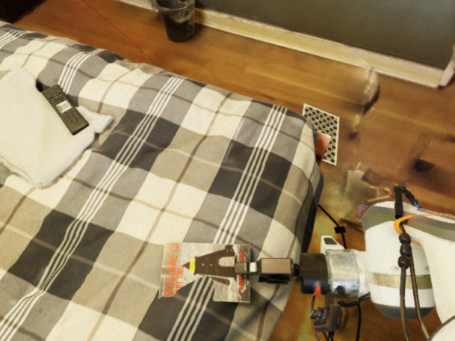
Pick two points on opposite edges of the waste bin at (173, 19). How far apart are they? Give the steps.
Physical span ~ 19.4 cm
Edge pixels: (160, 14), (194, 14)
Span in the image = 194 - 160 = 34 px
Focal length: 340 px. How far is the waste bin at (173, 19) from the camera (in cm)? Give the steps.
Distance from the camera = focal length * physical span / span in the image = 340 * 19.4 / 34 = 194.0 cm
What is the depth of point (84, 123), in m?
0.911
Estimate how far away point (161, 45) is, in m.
2.110
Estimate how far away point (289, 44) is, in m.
2.050
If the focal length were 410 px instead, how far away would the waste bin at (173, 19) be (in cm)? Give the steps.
Distance from the camera = focal length * physical span / span in the image = 410 * 19.4 / 34 = 233.9 cm
